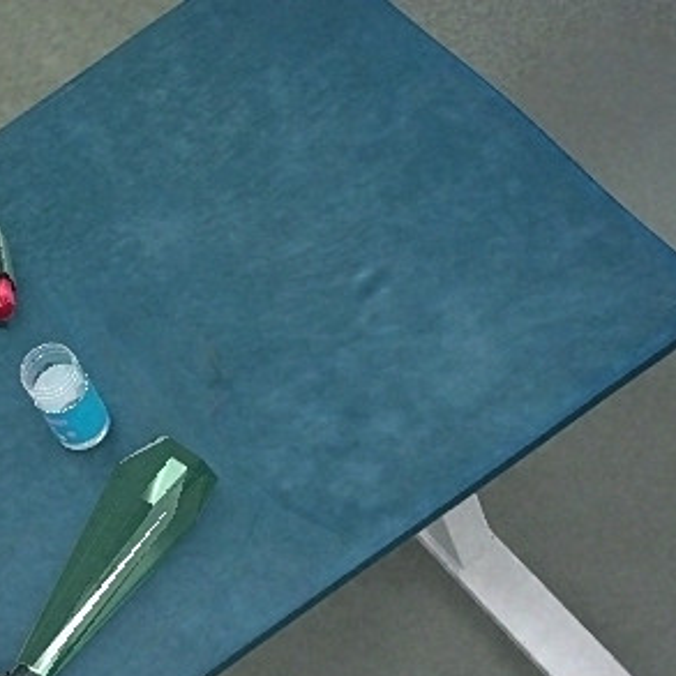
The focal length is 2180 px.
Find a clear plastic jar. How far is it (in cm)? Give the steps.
Location: (54, 372)
Edges: (35, 348), (95, 445)
Size in the image = √((95 - 35)² + (445 - 348)²) = 114 px
Physical size ≈ 11.3 cm
Distance = focal length × physical size / size in the image = 2180 × 11.3 / 114 = 216.1 cm
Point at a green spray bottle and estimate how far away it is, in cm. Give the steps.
Location: (155, 513)
Edges: (76, 541), (145, 580)
Size in the image = √((145 - 76)² + (580 - 541)²) = 79 px
Physical size ≈ 7.1 cm
Distance = focal length × physical size / size in the image = 2180 × 7.1 / 79 = 195.9 cm
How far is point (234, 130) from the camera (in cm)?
222.9
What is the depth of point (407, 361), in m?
2.013
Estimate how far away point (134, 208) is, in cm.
222.5
